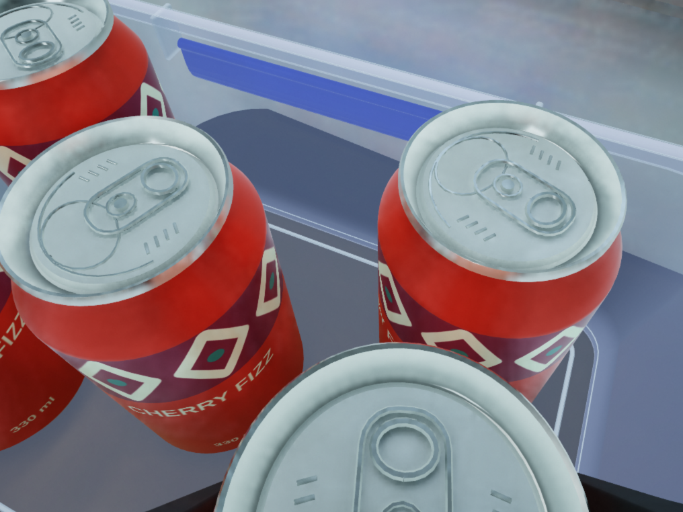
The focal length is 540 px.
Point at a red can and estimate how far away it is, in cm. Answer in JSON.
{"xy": [521, 249], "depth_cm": 12.5}
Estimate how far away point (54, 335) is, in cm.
12.4
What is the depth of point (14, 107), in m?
0.163
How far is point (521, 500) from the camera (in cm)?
8.3
